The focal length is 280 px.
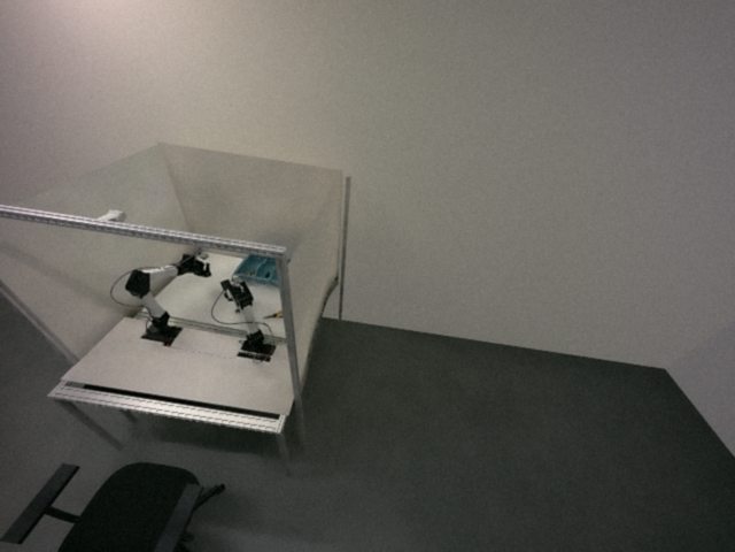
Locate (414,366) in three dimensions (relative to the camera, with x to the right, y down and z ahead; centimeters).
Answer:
(43.7, 84.7, 264.9)

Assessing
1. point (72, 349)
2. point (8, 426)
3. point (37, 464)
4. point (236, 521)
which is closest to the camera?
point (72, 349)

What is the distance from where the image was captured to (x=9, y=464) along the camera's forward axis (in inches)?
70.92

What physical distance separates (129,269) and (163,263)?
292 mm

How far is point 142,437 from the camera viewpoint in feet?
6.519

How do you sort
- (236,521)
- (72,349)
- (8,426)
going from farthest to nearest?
(8,426)
(236,521)
(72,349)

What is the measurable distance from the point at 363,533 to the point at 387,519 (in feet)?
0.547

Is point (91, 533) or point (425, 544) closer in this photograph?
point (91, 533)

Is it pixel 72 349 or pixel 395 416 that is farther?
pixel 395 416

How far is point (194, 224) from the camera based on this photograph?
2.261m

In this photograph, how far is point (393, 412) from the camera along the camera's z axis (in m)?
2.302

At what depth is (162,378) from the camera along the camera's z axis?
1.541 meters

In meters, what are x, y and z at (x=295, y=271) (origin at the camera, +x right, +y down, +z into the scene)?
(-0.298, -0.017, 1.170)

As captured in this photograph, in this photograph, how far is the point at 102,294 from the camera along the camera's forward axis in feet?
5.402

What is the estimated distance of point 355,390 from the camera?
2.410m

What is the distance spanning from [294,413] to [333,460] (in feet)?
1.503

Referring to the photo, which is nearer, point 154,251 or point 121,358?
point 121,358

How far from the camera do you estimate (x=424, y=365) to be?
2.670 m

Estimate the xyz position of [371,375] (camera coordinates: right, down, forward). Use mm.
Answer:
(36, 892, 2532)

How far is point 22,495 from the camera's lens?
5.568 ft

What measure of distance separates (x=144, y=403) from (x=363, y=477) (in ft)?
4.681

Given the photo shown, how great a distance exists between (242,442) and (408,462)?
120.1 cm

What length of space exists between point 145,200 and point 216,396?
1.347 metres
